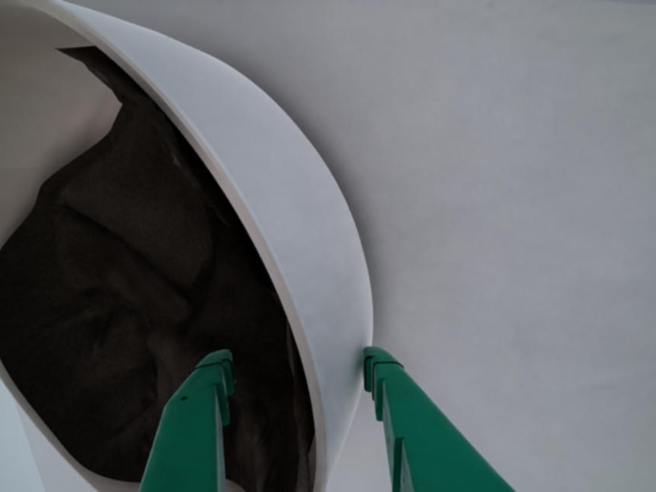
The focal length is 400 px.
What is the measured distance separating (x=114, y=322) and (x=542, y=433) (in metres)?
0.212

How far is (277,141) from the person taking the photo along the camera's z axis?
10.3 cm

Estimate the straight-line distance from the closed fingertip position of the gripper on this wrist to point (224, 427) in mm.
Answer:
91

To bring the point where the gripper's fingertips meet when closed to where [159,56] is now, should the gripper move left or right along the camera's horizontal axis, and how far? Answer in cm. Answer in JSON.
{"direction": "left", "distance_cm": 3.5}

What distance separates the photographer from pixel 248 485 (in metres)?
0.159

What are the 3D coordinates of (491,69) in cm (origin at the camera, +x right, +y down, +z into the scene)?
(4.4, -4.8, 10.7)

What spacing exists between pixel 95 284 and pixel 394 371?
0.189 metres

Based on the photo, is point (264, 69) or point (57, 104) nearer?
point (264, 69)

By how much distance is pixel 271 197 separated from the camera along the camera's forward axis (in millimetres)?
88

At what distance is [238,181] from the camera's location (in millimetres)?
80

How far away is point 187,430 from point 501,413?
0.111 m

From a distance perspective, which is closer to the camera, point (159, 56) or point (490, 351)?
point (159, 56)

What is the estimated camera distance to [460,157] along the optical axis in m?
0.119

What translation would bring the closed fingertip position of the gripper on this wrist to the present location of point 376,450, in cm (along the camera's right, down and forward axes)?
(2.5, 6.1, 6.2)

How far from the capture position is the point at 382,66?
0.121 meters

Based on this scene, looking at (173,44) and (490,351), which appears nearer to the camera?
(173,44)

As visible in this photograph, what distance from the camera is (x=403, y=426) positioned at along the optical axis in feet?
0.275

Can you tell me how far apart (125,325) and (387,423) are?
182 millimetres

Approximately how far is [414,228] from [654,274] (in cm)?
6.6

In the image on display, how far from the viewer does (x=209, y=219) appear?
0.518 feet

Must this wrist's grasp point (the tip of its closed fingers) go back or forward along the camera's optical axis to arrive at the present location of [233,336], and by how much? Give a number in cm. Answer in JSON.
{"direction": "forward", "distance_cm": 6.0}

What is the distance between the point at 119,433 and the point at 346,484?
119 mm

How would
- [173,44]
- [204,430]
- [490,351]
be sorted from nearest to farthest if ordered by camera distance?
[204,430] → [173,44] → [490,351]

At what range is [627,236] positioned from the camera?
0.105 m

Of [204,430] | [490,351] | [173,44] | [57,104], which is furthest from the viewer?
[57,104]

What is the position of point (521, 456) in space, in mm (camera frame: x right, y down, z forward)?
(71, 78, 145)

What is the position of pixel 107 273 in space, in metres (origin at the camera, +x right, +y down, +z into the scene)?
(-0.119, 0.015, 0.217)
